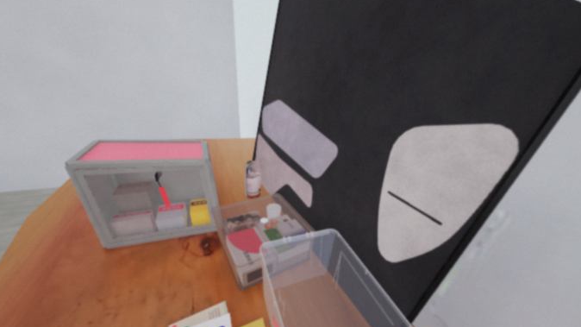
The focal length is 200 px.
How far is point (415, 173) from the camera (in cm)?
36.7
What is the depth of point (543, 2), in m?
0.242
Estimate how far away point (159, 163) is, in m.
0.514
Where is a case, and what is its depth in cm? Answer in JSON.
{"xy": [142, 208], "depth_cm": 54.7}
